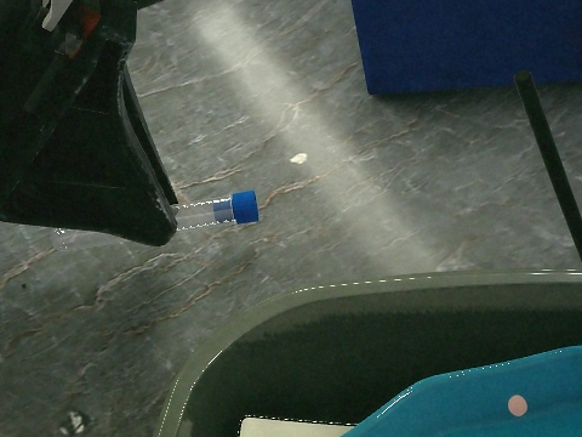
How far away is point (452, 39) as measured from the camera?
0.66 metres

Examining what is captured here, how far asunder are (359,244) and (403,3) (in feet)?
0.35

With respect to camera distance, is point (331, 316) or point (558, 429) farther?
point (331, 316)

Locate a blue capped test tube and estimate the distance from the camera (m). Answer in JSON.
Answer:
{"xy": [209, 219], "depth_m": 0.616}

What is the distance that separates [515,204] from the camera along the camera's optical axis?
2.054 ft

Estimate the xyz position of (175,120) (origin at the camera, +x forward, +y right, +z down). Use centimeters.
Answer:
(70.3, -5.3, -4.5)

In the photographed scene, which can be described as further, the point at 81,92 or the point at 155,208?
the point at 155,208

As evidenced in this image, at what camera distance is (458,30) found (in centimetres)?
66.0

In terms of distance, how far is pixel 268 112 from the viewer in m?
0.70

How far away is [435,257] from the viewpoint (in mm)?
613

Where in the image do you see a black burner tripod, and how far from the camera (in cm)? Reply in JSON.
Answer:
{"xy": [526, 91], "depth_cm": 48.6}

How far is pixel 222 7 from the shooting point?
760 mm

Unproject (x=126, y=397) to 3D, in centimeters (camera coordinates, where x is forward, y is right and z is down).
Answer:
(58.9, -6.3, 6.9)

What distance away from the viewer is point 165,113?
2.325 ft

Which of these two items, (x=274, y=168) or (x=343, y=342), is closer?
(x=343, y=342)

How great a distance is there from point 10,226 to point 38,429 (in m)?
0.12

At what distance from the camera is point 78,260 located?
25.52 inches

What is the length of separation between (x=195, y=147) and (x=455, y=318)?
0.673 ft

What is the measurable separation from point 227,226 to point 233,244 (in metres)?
0.01
